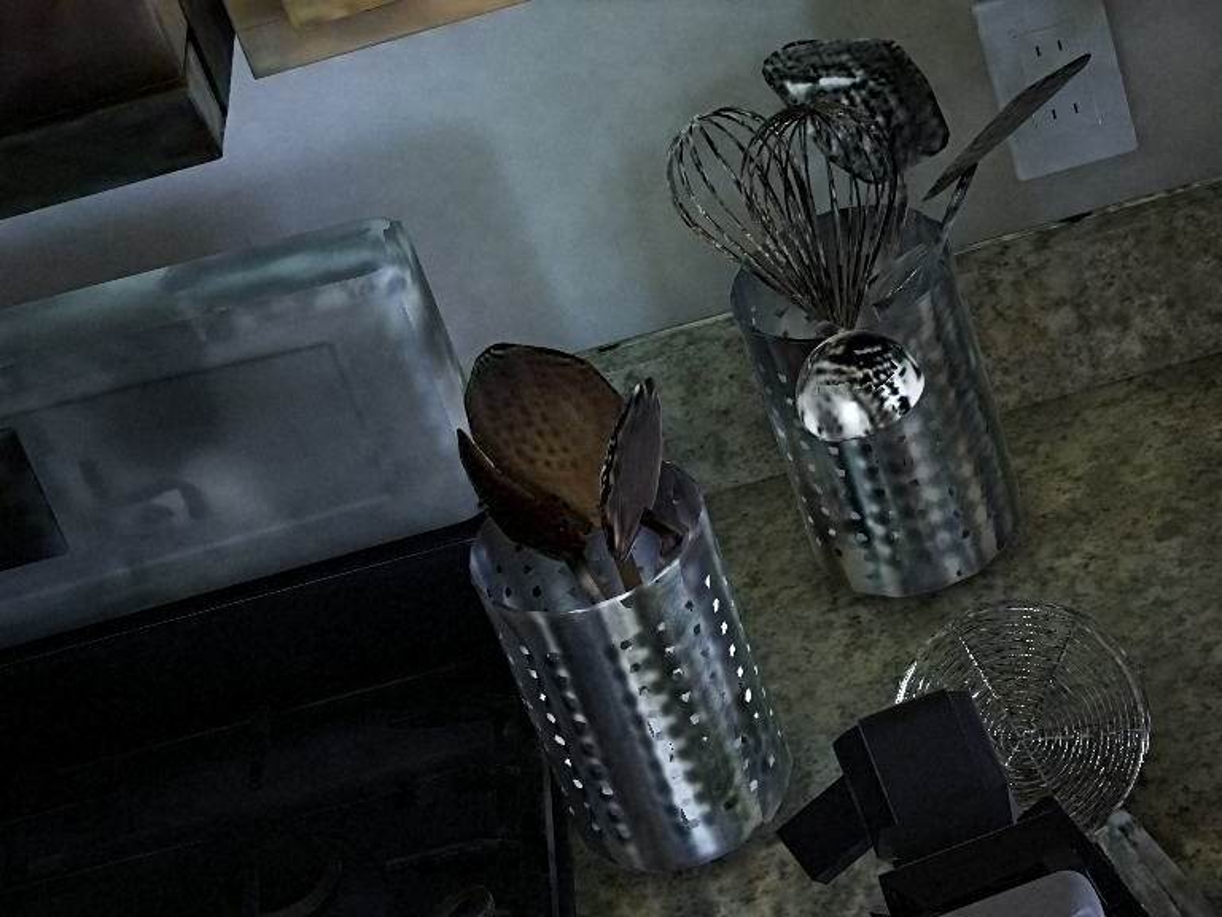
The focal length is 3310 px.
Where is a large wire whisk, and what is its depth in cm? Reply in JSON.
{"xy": [845, 323], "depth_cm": 173.5}
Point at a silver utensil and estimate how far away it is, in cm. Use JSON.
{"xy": [1130, 857], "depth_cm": 157.2}
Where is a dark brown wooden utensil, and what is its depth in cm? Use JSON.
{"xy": [521, 507], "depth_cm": 164.3}
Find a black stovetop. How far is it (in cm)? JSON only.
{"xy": [529, 814], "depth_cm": 171.2}
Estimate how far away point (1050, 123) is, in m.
1.816
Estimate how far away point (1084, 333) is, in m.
1.876
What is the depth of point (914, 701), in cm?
123.7
